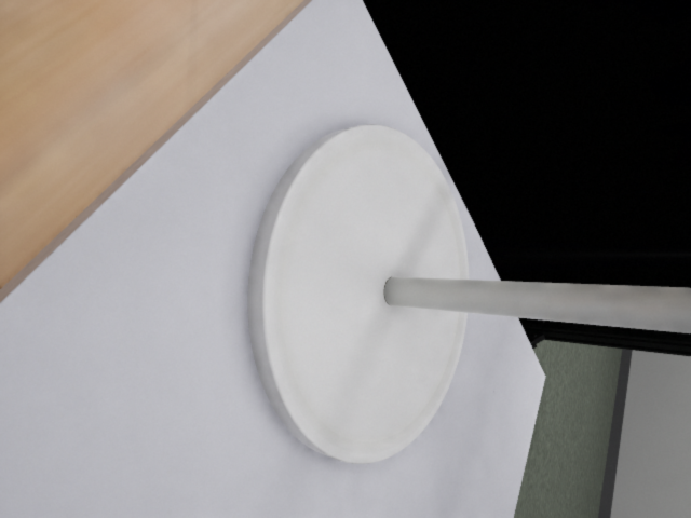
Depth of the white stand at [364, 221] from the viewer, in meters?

Approximately 0.261 m.

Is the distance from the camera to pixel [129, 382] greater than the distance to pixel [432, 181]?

No.

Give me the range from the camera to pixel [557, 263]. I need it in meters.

Approximately 1.701 m.

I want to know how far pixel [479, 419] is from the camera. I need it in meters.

Approximately 0.405 m.

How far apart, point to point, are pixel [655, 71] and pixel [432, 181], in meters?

Approximately 1.052 m.

